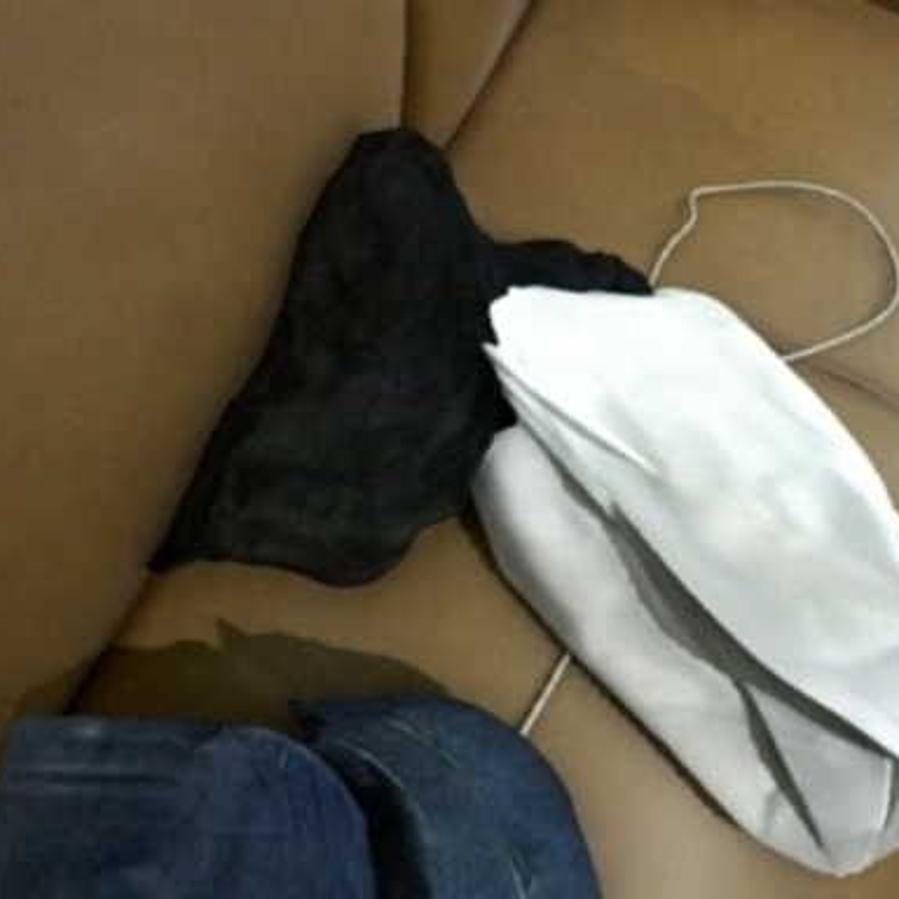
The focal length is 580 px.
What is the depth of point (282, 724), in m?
0.294
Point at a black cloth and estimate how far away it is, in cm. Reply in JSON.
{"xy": [387, 237], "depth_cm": 27.5}
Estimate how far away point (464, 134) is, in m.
0.529
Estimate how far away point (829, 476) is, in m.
0.258
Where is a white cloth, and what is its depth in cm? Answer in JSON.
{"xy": [696, 506], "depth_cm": 25.5}
